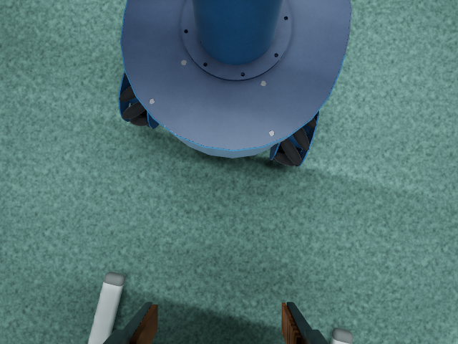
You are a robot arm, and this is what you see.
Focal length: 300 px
How deep is the surface at (255, 4) relative to the fingertips, in the gripper's pointing direction?
Approx. 28.5 centimeters.
Which direction and how far sideways to align the fingertips with the surface at (255, 4)?
Close to 4.6 centimeters right.
Estimate the vertical offset, in the gripper's own frame, from the end-effector axis to the surface at (255, 4).
Shift 34.4 centimeters up to line up.
